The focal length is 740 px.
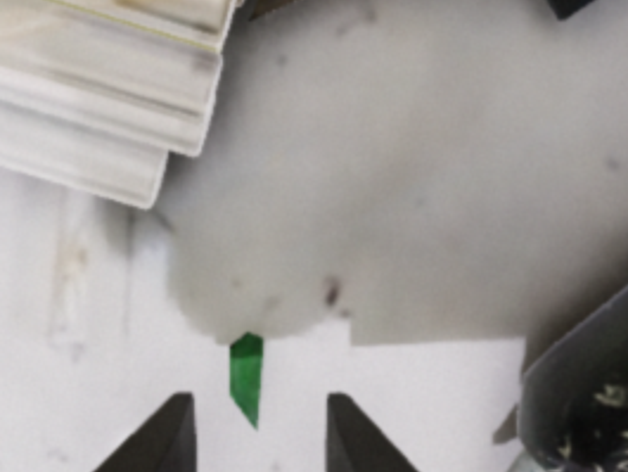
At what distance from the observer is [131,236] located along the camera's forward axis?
127 millimetres

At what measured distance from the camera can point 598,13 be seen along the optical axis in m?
0.12

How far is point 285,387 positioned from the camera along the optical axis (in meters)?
0.14

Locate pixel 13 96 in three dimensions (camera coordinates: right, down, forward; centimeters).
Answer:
(-4.7, -2.1, 11.0)

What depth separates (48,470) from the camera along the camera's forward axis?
138 millimetres

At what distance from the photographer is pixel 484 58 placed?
12.2 centimetres

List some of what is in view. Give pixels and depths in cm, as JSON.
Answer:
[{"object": "green scrap", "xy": [245, 349], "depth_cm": 13.1}]

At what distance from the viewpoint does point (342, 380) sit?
0.14 m

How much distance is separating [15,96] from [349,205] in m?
0.06

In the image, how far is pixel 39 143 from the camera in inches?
4.36

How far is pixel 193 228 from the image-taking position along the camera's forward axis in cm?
12.7

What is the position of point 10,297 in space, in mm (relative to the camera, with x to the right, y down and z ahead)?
(-55, 11, 129)
